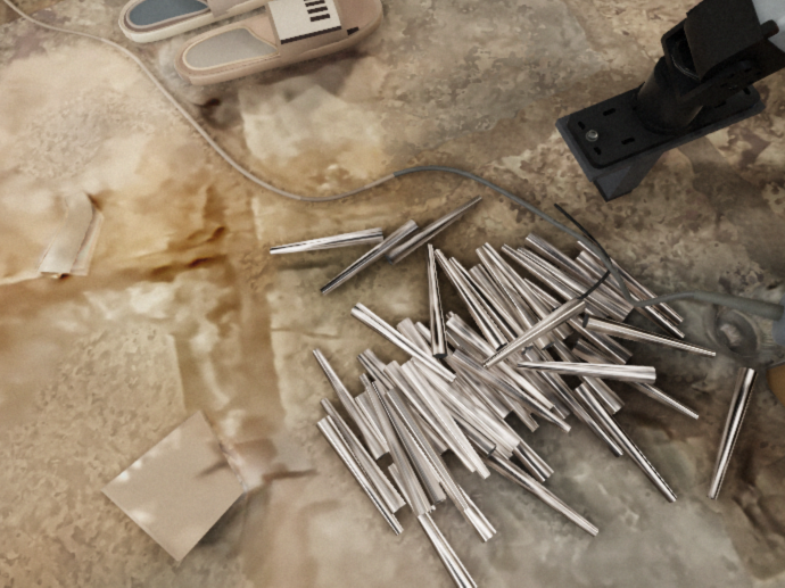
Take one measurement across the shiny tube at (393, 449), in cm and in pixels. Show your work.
Real size ≈ 15.5 cm
Opposite edges: (365, 390), (424, 512)
Size in the image = √((424 − 365)² + (512 − 390)²) = 136 px
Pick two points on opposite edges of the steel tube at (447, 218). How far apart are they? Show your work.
Real size ≈ 16.1 cm
Opposite edges: (387, 259), (481, 196)
Size in the image = √((481 − 387)² + (259 − 196)²) = 113 px
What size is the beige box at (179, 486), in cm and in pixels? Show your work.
Real size ≈ 12.7 cm
Opposite edges: (149, 449), (212, 526)
Size in the image = √((212 − 149)² + (526 − 449)²) = 99 px
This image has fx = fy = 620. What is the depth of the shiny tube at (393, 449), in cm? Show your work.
Distance = focal length × real size / size in the image = 620 × 15.5 / 136 = 70.7 cm
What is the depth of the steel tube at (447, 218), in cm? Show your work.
Distance = focal length × real size / size in the image = 620 × 16.1 / 113 = 88.3 cm
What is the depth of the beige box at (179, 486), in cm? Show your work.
Distance = focal length × real size / size in the image = 620 × 12.7 / 99 = 79.5 cm
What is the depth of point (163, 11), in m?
1.02
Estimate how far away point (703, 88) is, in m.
0.58
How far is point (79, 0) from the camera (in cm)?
107.8
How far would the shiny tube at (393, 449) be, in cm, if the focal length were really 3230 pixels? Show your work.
Distance = focal length × real size / size in the image = 3230 × 15.5 / 136 = 368.1 cm
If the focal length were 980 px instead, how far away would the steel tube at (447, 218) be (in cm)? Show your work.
Distance = focal length × real size / size in the image = 980 × 16.1 / 113 = 139.6 cm
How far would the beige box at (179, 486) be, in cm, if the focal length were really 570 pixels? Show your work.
Distance = focal length × real size / size in the image = 570 × 12.7 / 99 = 73.1 cm
